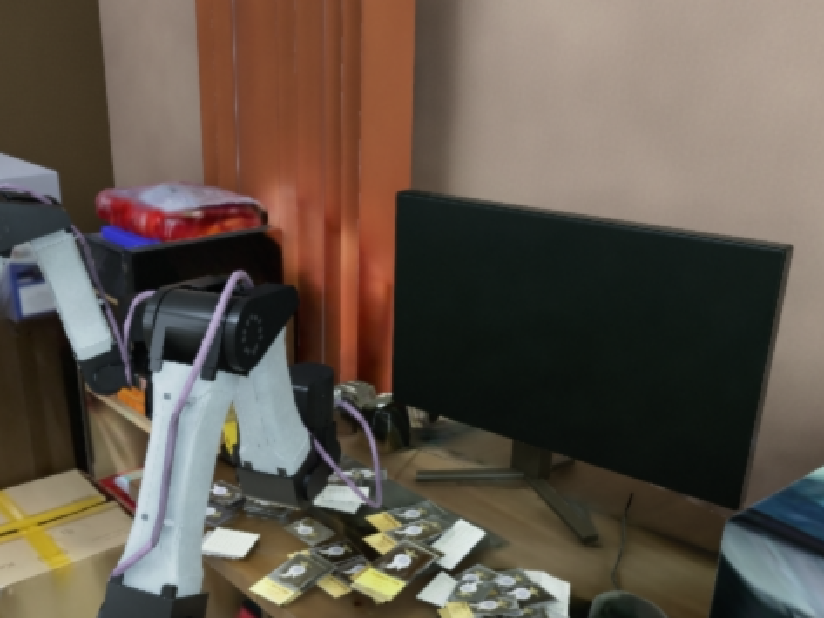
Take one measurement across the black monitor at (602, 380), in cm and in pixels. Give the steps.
Actual size: about 48.9 cm
Edge pixels: (392, 350), (764, 404)
Apparent size = sqrt((764 - 392)^2 + (404 - 350)^2) = 376 px
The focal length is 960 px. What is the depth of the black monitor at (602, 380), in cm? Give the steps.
Depth = focal length * actual size / apparent size = 960 * 48.9 / 376 = 124.9 cm
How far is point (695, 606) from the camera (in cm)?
105.2
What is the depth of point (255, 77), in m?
1.881
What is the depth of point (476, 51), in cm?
146.0
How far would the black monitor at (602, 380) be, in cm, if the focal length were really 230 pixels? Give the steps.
Depth = focal length * actual size / apparent size = 230 * 48.9 / 376 = 29.9 cm
